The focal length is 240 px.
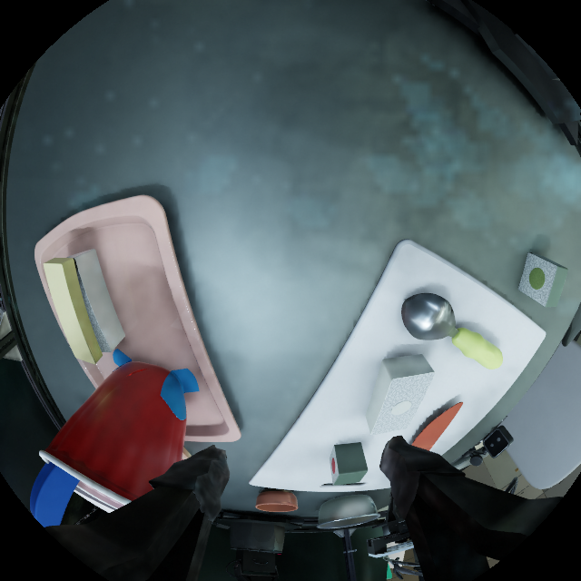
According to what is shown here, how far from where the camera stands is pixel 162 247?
0.114m

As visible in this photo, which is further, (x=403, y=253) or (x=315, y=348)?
(x=315, y=348)

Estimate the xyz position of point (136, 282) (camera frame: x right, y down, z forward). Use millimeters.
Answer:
(-101, -5, 132)

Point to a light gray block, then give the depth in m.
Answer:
(84, 265), 0.110 m

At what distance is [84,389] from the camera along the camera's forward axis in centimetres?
18.6

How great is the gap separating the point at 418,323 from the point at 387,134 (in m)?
0.114

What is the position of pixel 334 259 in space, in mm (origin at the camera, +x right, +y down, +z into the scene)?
(25, -18, 132)

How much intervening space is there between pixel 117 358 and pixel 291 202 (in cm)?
18.5

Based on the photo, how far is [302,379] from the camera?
0.170m

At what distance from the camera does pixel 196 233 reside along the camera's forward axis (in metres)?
0.124

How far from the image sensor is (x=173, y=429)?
0.123 meters

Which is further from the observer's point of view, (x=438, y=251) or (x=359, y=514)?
(x=359, y=514)

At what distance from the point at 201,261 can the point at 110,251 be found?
0.068 meters

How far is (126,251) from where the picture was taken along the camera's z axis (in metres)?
0.123

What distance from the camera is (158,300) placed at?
13.8cm

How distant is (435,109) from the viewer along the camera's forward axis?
0.306 feet

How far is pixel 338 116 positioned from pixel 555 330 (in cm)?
37.9

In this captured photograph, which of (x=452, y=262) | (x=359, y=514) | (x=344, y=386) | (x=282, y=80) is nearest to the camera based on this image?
(x=282, y=80)

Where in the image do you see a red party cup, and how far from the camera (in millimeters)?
(134, 434), 94 millimeters
